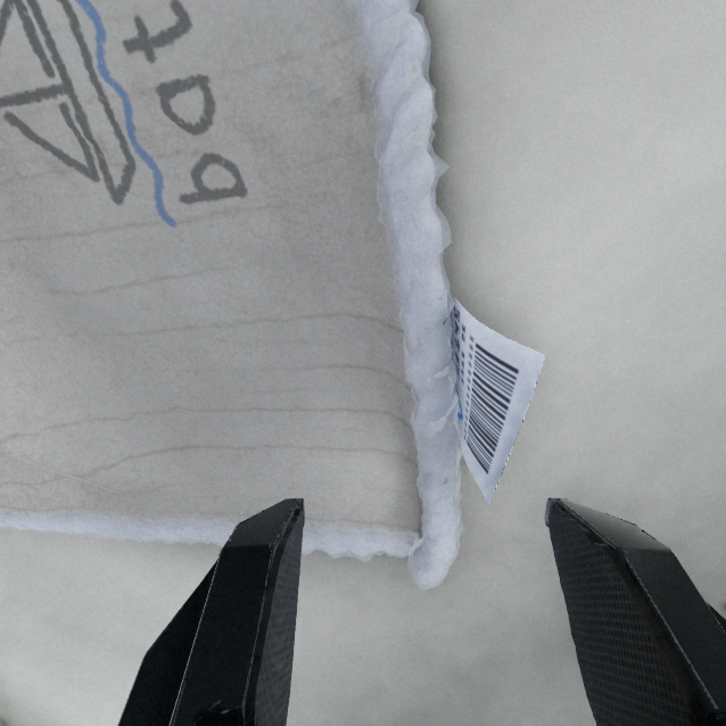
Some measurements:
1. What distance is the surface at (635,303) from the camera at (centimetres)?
11.3
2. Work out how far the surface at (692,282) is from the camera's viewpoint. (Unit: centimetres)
10.8
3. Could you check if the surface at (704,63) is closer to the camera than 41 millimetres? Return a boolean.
False
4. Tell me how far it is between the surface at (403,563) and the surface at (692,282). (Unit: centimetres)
10.6
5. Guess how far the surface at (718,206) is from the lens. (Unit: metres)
0.100
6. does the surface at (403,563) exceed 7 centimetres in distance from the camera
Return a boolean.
True
